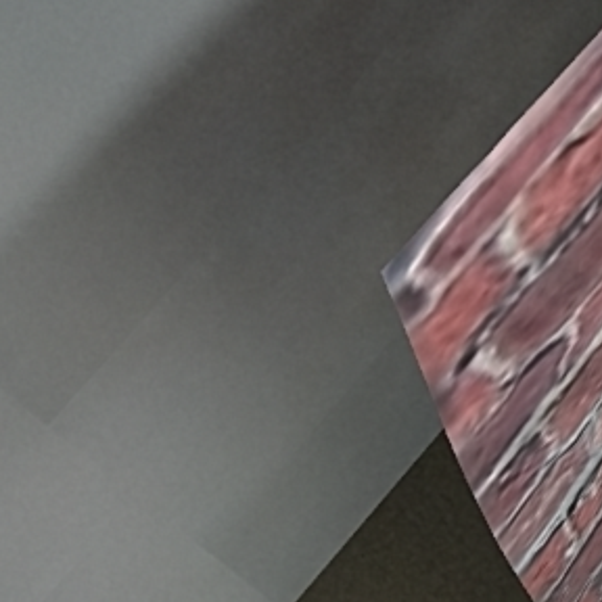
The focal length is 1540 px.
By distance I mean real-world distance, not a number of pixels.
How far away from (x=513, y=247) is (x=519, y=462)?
201 mm

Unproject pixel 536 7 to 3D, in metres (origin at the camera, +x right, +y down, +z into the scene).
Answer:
(0.318, -0.395, 2.090)

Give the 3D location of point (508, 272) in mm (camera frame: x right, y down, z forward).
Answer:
(108, -15, 797)

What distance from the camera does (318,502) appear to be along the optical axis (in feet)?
7.91

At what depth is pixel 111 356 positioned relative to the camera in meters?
1.82

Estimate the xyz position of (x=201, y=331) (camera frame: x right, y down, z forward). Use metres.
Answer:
(-0.124, 0.038, 1.930)

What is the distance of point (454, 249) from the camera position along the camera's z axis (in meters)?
0.75

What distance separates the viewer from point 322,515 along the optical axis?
2.45m

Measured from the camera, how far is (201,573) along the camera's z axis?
7.420ft

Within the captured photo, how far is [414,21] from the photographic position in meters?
1.91

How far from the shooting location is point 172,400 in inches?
77.33

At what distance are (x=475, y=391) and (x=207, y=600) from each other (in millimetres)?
1550

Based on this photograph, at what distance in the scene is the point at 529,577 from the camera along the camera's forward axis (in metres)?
1.05

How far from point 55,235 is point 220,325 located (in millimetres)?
360

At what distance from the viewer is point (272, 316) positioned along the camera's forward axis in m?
2.03
